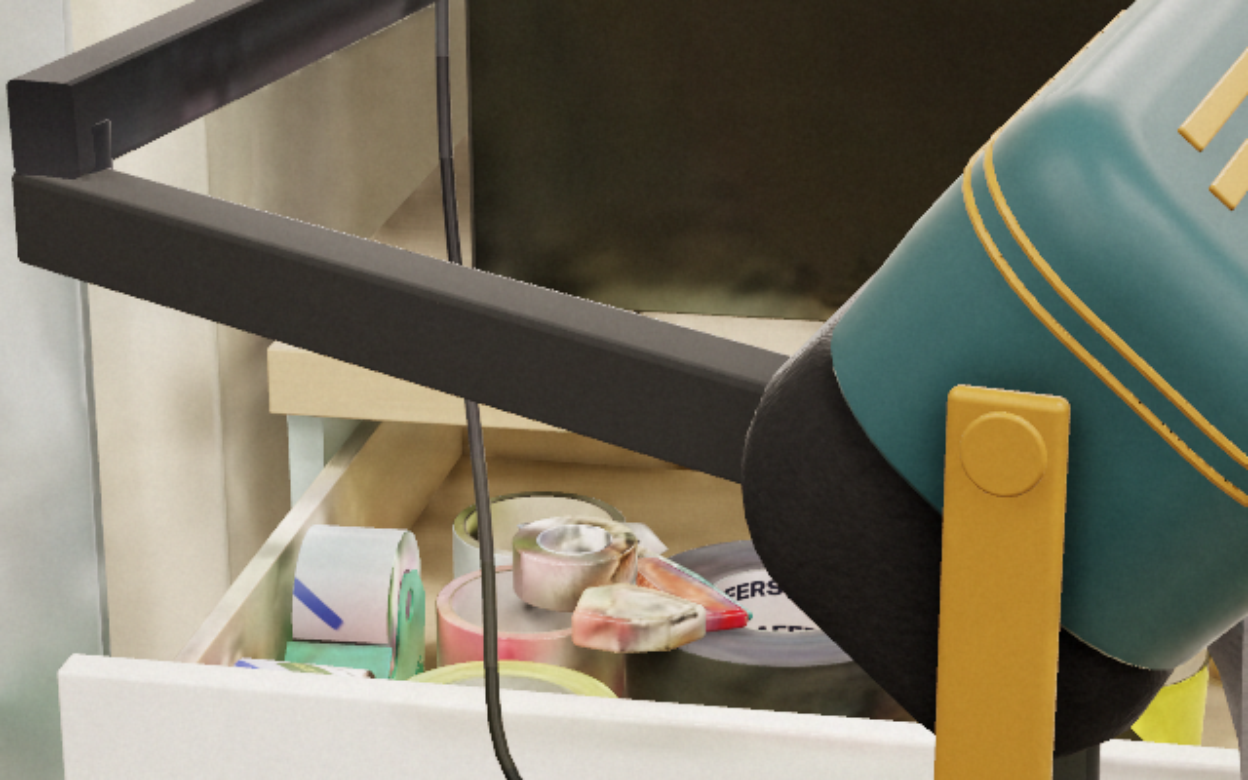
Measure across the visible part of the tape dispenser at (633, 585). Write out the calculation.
True size ≈ 9.8 cm
Edge pixels: (513, 585), (713, 585)
Size in the image = 713 − 513 = 200 px
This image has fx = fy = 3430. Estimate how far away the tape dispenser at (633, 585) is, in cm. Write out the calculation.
Depth = focal length × true size / size in the image = 3430 × 9.8 / 200 = 168.1 cm
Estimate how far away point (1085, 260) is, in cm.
59.9
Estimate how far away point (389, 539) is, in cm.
166.4
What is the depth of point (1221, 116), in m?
0.646
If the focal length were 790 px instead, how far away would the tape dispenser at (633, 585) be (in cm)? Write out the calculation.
Depth = focal length × true size / size in the image = 790 × 9.8 / 200 = 38.7 cm
